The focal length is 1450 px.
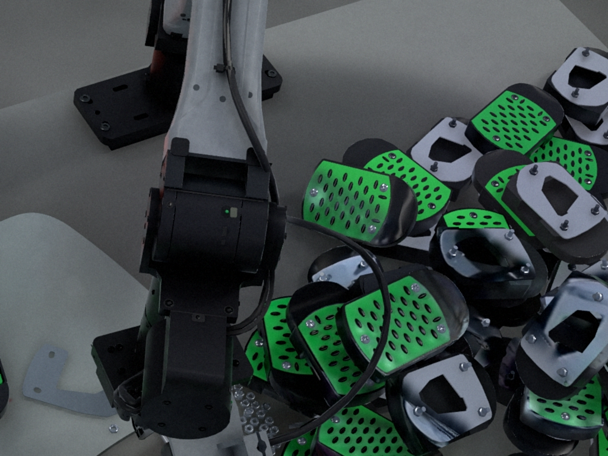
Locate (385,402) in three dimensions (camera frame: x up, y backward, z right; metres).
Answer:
(-0.140, -1.169, 0.066)

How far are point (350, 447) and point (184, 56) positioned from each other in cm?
41.1

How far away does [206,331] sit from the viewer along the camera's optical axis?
0.902m

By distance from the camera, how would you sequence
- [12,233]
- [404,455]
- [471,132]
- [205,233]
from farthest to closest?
1. [471,132]
2. [12,233]
3. [404,455]
4. [205,233]

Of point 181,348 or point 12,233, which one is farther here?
point 12,233

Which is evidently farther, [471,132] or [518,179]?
[471,132]

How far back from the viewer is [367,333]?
111.9 cm

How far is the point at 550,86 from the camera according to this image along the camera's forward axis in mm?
1464

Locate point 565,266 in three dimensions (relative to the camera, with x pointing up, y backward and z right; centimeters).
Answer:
(-3.5, -130.9, 23.6)

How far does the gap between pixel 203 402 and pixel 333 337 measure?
27.3cm

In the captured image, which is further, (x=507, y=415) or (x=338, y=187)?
(x=338, y=187)

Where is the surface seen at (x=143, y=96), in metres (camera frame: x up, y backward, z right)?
(0.124, -1.370, -0.151)

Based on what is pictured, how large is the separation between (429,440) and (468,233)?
0.206 metres

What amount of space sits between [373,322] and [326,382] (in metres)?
0.060

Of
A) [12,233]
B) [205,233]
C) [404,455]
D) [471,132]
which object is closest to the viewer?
[205,233]

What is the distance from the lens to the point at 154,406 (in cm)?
90.2

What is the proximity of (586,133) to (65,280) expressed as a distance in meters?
0.552

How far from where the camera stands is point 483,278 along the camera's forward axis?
121.5 cm

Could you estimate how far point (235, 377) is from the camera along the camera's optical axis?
3.394 feet

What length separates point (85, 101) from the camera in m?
1.348

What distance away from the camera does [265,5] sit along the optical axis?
0.937 metres

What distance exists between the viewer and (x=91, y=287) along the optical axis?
1.240m

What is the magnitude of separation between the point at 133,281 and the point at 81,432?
0.159m
